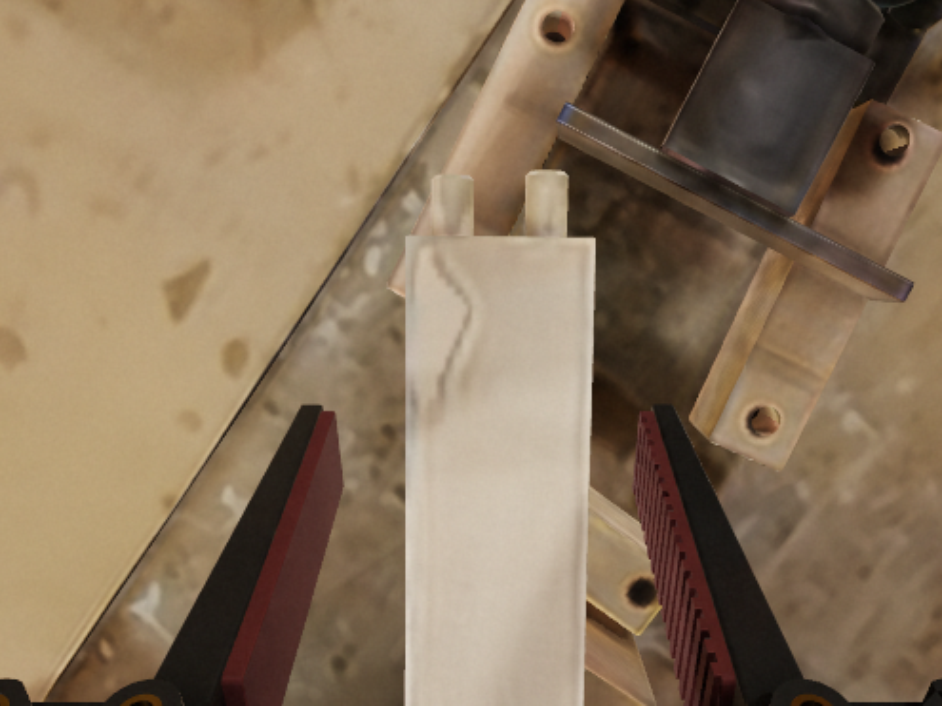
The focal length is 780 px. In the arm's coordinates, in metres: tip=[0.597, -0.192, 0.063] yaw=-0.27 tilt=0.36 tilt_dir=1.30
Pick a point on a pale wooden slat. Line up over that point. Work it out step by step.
Pale wooden slat: at (493, 339)
Spot straight below the gripper: (489, 416)
Error right in the picture ≈ 0.001 m
Error up in the picture ≈ 0.022 m
Picture right, in the arm's axes = (cos(yaw), sin(yaw)) = (cos(-0.27), sin(-0.27)) = (0.964, -0.267)
Picture up, in the arm's axes = (-sin(yaw), cos(yaw)) = (0.267, 0.964)
Move = error right × picture right + error up × picture up = 0.001 × (0.964, -0.267) + 0.022 × (0.267, 0.964) = (0.007, 0.021) m
Goal = tip + move = (0.597, -0.192) + (0.007, 0.021) = (0.604, -0.171) m
Length of the move = √(0.007² + 0.021²) = 0.022 m
Lined up before the move (within 0.02 m)? 0.022 ≥ 0.02, so no
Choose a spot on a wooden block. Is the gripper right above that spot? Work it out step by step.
Wooden block: at (756, 387)
Spot straight below the gripper: (489, 416)
Error right in the picture ≈ 0.080 m
Error up in the picture ≈ 0.001 m
Picture right, in the arm's axes = (cos(yaw), sin(yaw)) = (cos(-0.27), sin(-0.27)) = (0.964, -0.267)
Picture up, in the arm's axes = (-sin(yaw), cos(yaw)) = (0.267, 0.964)
Move = error right × picture right + error up × picture up = 0.080 × (0.964, -0.267) + 0.001 × (0.267, 0.964) = (0.077, -0.020) m
Goal = tip + move = (0.597, -0.192) + (0.077, -0.020) = (0.674, -0.212) m
Length of the move = √(0.077² + (-0.020)²) = 0.080 m
Lined up (within 0.02 m)? 0.080 ≥ 0.02, so no
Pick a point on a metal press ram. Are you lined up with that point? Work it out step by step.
Metal press ram: at (729, 153)
Spot straight below the gripper: (489, 416)
Error right in the picture ≈ 0.059 m
Error up in the picture ≈ 0.066 m
Picture right, in the arm's axes = (cos(yaw), sin(yaw)) = (cos(-0.27), sin(-0.27)) = (0.964, -0.267)
Picture up, in the arm's axes = (-sin(yaw), cos(yaw)) = (0.267, 0.964)
Move = error right × picture right + error up × picture up = 0.059 × (0.964, -0.267) + 0.066 × (0.267, 0.964) = (0.074, 0.048) m
Goal = tip + move = (0.597, -0.192) + (0.074, 0.048) = (0.671, -0.144) m
Length of the move = √(0.074² + 0.048²) = 0.088 m
Lined up (within 0.02 m)? 0.088 ≥ 0.02, so no
